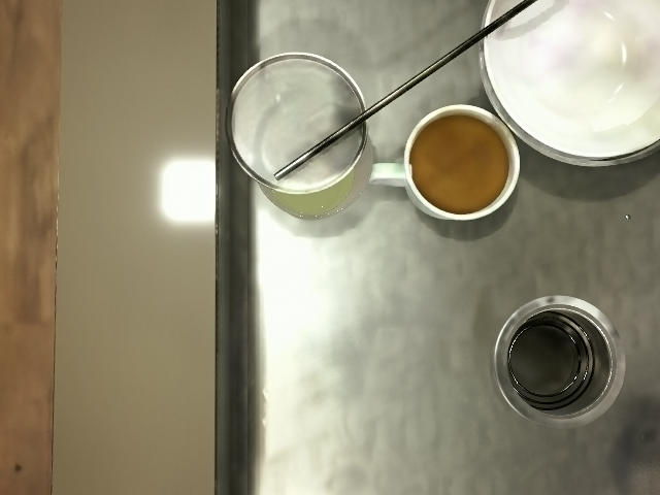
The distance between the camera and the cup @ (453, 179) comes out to 67.3 cm.
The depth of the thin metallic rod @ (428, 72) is 60.4 cm.
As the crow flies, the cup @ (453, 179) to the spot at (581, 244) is 13.7 cm.
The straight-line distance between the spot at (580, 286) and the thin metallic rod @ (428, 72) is 24.1 cm.
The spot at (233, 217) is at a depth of 71.0 cm.
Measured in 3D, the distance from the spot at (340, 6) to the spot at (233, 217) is 20.1 cm.
